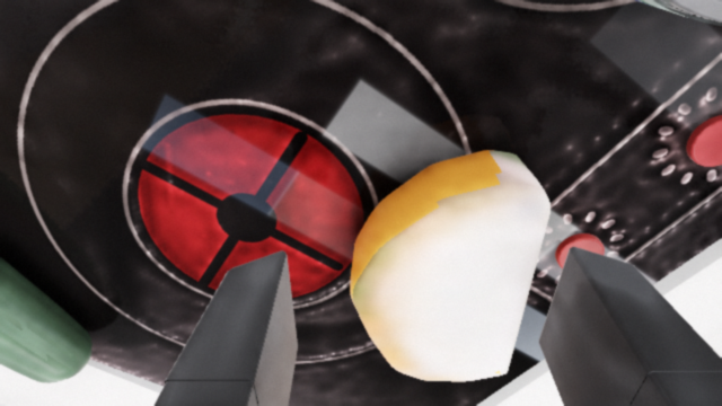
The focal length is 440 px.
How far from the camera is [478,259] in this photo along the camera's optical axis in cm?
9.0

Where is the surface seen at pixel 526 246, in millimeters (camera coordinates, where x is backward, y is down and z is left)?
(-88, 9, -33)

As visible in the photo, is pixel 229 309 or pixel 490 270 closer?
pixel 229 309

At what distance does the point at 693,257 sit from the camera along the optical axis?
4.45 inches

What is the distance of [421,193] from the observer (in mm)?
92

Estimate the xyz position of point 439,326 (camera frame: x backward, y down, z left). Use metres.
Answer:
(-0.101, 0.028, -0.018)

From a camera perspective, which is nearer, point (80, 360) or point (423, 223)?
point (423, 223)

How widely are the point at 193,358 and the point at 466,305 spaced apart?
0.193ft

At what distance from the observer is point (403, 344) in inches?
4.12

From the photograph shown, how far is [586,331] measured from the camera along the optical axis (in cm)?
7.5

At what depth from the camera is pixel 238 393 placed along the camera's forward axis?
56 millimetres

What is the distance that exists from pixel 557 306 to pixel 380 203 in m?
0.043

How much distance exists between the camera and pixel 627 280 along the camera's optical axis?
0.240 ft

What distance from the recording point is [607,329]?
6.9 cm

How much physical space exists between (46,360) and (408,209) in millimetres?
104

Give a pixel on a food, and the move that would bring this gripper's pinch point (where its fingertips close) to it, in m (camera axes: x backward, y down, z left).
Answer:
(450, 290), offset (-0.008, -0.001, -0.007)

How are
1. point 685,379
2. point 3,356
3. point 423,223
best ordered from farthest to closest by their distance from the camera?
point 3,356
point 423,223
point 685,379

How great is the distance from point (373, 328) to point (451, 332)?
18 mm
